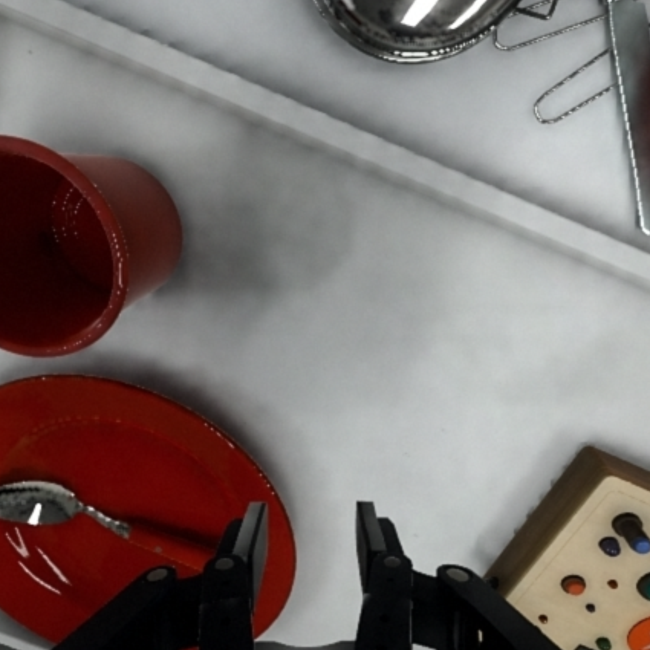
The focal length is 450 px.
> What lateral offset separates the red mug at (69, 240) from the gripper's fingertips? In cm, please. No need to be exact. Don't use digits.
left by fourteen centimetres
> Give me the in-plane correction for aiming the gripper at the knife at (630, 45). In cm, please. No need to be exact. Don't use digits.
right by fifteen centimetres / up by twenty centimetres
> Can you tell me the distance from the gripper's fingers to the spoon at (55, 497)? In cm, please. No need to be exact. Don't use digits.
twenty-four centimetres
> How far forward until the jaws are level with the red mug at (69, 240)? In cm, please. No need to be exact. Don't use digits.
nine centimetres
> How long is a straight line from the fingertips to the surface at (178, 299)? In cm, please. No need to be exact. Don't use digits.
fifteen centimetres
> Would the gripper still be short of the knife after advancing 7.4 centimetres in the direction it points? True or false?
false
